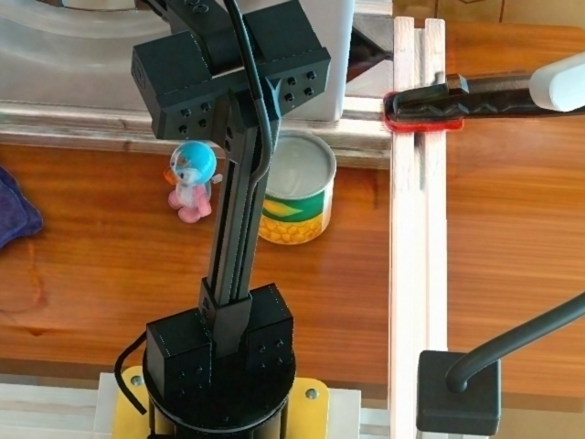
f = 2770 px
Operator: From the camera, how far is point column 494, row 282?
1) 6.7 ft 2) 12.7 ft
Robot: 1
Operator: does point column 350, row 291 exceed 8.5 ft in distance from the camera
1) Yes 2) No
Robot: 2
Operator: How far away from the viewer does point column 526, row 49 sit?
1) 12.8 ft 2) 4.0 ft 3) 7.2 ft
Robot: 3
Operator: What's the camera's distance to point column 118, row 364?
1) 3.8 ft 2) 9.1 ft 3) 2.5 ft 4) 5.9 ft
Robot: 4
Operator: How far does the camera sit from point column 276, row 433?
1) 0.7 ft 2) 3.0 ft 3) 1.5 ft 4) 6.0 ft
Robot: 4
Operator: How far is point column 350, row 235 from where the picture was taken?
1) 2.4 ft 2) 3.4 ft 3) 6.8 ft 4) 4.8 ft
Robot: 3
Operator: Please determine how far apart point column 526, row 49 and point column 494, row 282 are.
1) 1.3 ft 2) 0.8 ft 3) 0.5 ft 4) 2.1 ft
Robot: 2
